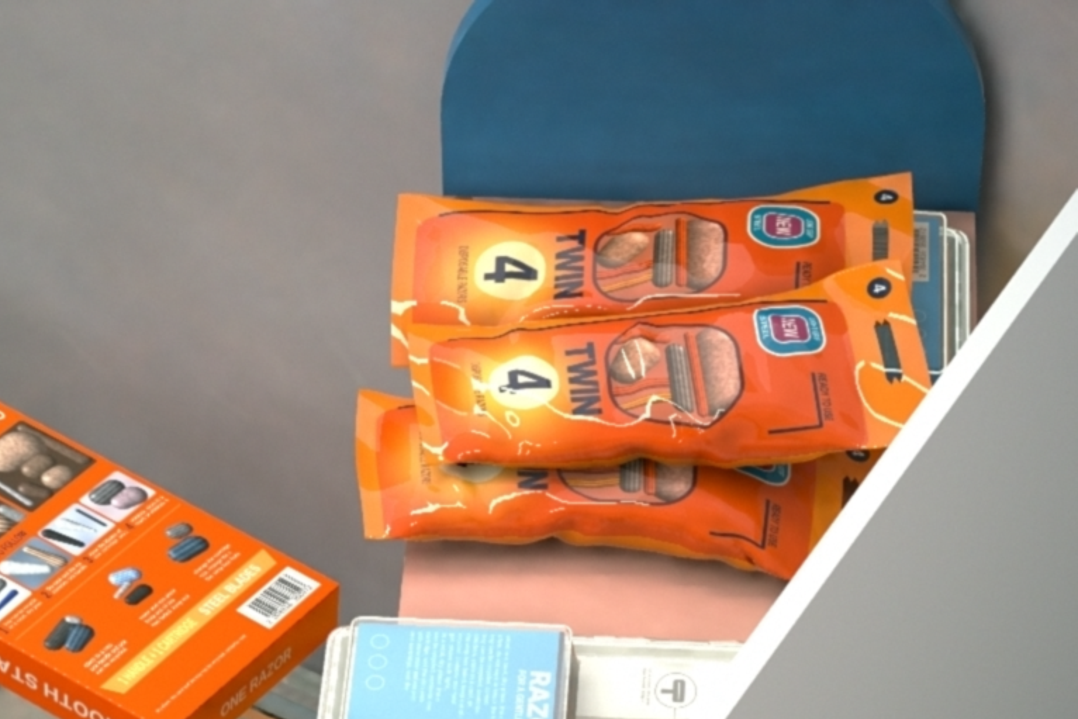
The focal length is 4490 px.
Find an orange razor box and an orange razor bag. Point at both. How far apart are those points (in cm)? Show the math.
Orange razor box: pixel (114, 646), depth: about 161.0 cm
Orange razor bag: pixel (563, 410), depth: about 153.9 cm
Offset across the image: about 17.9 cm
Depth offset = 161.0 - 153.9 = 7.1 cm
Straight-line distance = sqrt(offset across the image^2 + depth offset^2) = sqrt(17.9^2 + 7.1^2) = 19.3 cm
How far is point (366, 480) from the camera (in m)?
1.556
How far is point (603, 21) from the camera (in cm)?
161.1
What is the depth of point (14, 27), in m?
1.920
